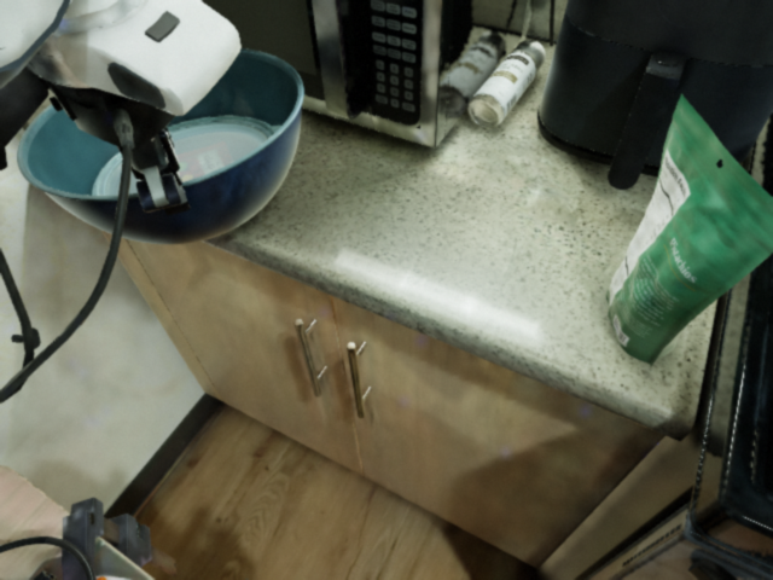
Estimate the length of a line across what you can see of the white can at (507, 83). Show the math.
Physical span ≈ 5.0 cm
Endpoints: (493, 72), (521, 94)
Span in pixels = √((521 − 493)² + (94 − 72)²) = 36 px
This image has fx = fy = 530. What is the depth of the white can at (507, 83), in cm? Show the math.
Distance from the camera = focal length × physical span / span in pixels = 530 × 5.0 / 36 = 73.6 cm
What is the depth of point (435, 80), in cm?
60.4
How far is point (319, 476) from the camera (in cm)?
131.1
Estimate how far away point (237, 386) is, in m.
1.154
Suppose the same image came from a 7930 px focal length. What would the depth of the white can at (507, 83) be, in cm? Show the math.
Distance from the camera = focal length × physical span / span in pixels = 7930 × 5.0 / 36 = 1101.4 cm
